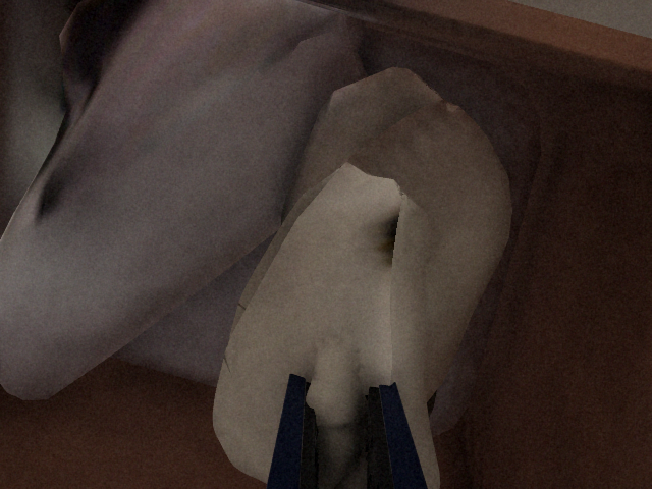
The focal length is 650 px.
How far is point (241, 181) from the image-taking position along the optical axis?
0.223 meters

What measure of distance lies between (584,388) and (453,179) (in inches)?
3.34

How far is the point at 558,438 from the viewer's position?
21.6 centimetres

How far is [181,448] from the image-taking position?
28.6cm

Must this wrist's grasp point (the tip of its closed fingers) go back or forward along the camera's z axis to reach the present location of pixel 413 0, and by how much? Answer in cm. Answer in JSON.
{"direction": "back", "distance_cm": 3.9}

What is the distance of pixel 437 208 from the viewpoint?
163 mm

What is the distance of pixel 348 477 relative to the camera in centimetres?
14.1

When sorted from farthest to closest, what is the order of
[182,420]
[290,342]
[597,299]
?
[182,420] → [597,299] → [290,342]

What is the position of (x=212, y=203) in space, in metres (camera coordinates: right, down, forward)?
(-0.039, -0.014, 0.221)

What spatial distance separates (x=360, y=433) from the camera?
141 millimetres

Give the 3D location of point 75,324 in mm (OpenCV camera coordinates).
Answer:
(-86, 28, 223)

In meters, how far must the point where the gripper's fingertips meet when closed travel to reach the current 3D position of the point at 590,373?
0.093

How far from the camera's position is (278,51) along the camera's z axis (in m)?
0.222

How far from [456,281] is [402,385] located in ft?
0.107

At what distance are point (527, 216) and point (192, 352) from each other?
171 millimetres

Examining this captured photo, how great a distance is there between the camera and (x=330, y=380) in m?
0.134

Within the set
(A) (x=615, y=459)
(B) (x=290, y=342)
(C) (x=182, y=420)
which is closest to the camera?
(B) (x=290, y=342)

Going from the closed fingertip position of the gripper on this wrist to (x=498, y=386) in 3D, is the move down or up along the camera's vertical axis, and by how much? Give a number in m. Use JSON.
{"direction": "down", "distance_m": 0.024}

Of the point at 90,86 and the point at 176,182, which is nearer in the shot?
the point at 176,182

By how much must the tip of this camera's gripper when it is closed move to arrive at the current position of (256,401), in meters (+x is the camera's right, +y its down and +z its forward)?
(-0.020, -0.004, 0.006)

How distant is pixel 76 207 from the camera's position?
0.680 feet

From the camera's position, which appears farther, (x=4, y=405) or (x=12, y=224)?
(x=4, y=405)

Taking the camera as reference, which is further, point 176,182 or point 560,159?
point 560,159

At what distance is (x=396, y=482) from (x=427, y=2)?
82 millimetres

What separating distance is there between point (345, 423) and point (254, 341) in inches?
1.19

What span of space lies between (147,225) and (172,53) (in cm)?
5.8

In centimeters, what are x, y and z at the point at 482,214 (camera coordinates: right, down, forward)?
(4.2, -0.8, 17.2)
